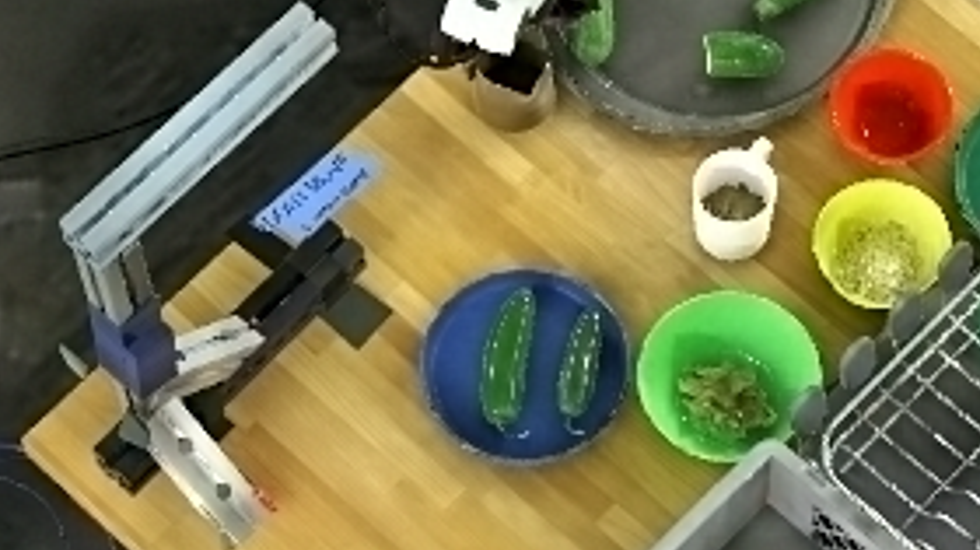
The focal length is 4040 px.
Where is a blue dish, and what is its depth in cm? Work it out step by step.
Location: (554, 292)
Endpoints: (420, 367), (629, 367)
Span in pixels = 629 − 420 = 209 px
Physical span ≈ 18.5 cm
Depth = focal length × physical span / span in pixels = 4040 × 18.5 / 209 = 357.6 cm
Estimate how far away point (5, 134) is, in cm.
456.9
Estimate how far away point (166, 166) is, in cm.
319.3
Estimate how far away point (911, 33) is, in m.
3.693
